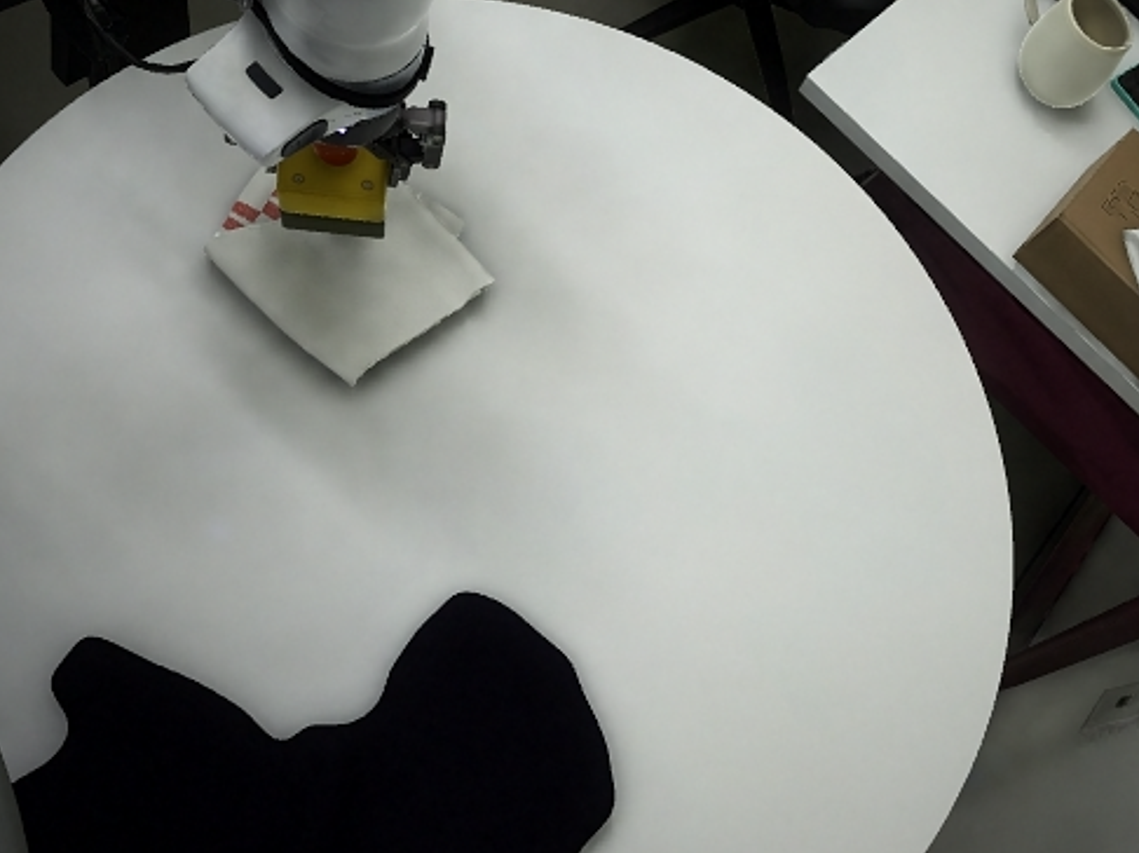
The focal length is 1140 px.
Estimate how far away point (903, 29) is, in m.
1.277
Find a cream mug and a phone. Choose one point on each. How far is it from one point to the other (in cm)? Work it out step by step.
Cream mug: at (1093, 24), depth ≈ 130.6 cm
Phone: at (1130, 85), depth ≈ 136.6 cm
Offset in the image plane ≈ 8.3 cm
Depth offset = 136.6 − 130.6 = 6.0 cm
Total distance = √(offset in the image plane² + depth offset²) = √(8.3² + 6.0²) = 10.2 cm
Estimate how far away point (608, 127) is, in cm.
107.8
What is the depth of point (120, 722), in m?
0.718
